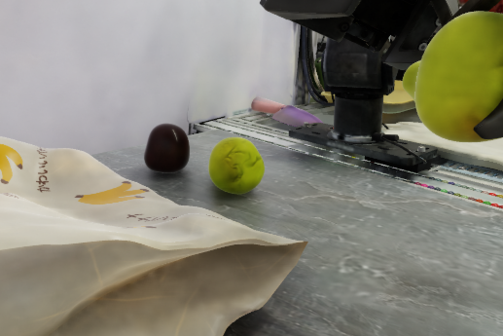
The z-distance from the camera to the green pear at (x=445, y=71) is 10 inches.
The true width of the dark purple mangosteen is 2 inches.
